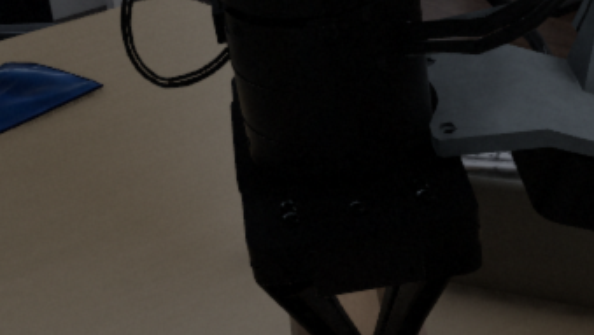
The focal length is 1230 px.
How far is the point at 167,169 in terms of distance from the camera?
0.913 metres

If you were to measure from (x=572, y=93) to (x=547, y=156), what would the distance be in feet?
0.074

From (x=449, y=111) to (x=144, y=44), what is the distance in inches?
33.80

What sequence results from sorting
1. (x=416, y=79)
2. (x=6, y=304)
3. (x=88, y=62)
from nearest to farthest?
(x=416, y=79)
(x=6, y=304)
(x=88, y=62)

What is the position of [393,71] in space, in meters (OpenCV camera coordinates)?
(0.027, -0.027, 0.343)

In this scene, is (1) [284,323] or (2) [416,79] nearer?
(2) [416,79]

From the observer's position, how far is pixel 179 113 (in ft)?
3.331

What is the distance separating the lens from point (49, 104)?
3.491 ft

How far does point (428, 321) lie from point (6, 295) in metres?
0.267

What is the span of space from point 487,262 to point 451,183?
13.64 inches

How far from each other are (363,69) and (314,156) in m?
0.031

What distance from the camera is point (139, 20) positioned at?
4.181 ft

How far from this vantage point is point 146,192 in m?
0.880

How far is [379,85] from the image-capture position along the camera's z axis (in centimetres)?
34.2

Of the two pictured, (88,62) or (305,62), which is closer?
(305,62)

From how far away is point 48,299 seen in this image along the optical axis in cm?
75.3

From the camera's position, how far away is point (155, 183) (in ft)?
2.927

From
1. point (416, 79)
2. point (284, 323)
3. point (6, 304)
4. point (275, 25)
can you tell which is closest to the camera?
point (275, 25)

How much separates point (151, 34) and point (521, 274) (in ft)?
2.085

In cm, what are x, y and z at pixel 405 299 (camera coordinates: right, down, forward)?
(3.5, 4.3, 40.4)

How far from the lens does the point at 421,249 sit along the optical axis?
0.344 m

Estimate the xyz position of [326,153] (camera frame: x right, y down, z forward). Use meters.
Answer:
(0.008, -0.004, 0.351)
